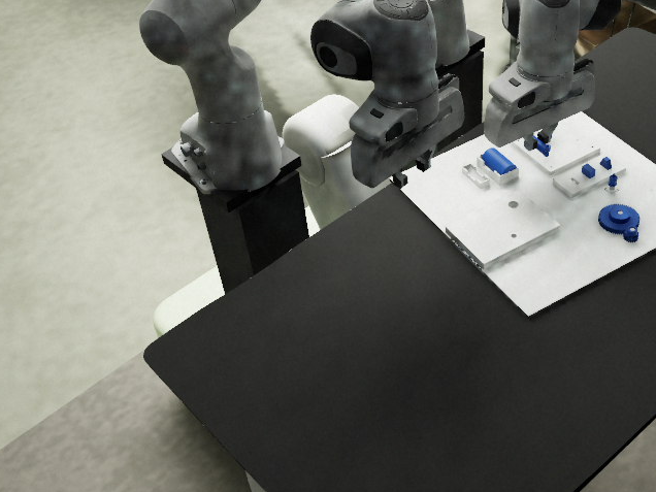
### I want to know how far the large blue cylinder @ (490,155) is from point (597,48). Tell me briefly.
The straight-line distance between the large blue cylinder @ (490,155) and point (597,48) is 0.43 meters.

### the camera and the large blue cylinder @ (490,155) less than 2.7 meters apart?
yes

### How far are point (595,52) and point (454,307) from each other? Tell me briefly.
The 3D distance between point (595,52) and point (454,307) comes to 0.73 meters.

